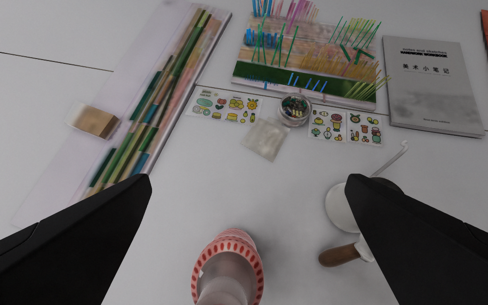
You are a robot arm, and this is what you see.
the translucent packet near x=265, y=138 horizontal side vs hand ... right
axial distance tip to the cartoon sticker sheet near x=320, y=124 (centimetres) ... 29.6
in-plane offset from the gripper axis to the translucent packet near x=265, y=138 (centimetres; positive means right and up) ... (+4.0, -9.6)
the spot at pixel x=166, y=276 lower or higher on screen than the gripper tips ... lower
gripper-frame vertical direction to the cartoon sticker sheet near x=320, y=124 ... down
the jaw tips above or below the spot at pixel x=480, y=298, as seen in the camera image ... above
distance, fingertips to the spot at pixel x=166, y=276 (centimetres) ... 30.2
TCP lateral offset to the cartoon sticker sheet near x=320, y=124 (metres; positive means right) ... +0.152
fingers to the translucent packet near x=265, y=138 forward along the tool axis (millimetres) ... 269
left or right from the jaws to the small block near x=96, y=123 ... left
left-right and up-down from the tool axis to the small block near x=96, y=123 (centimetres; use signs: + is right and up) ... (-27.5, -6.6)
